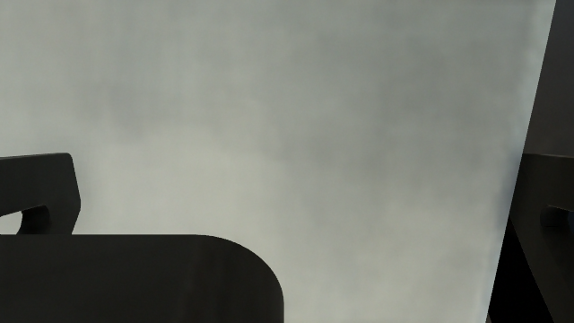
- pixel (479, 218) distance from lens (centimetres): 11
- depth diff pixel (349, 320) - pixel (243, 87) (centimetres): 2
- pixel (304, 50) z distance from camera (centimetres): 11
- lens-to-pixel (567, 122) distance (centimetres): 67
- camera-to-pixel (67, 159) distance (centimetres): 11
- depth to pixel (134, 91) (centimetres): 12
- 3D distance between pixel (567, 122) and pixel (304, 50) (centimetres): 67
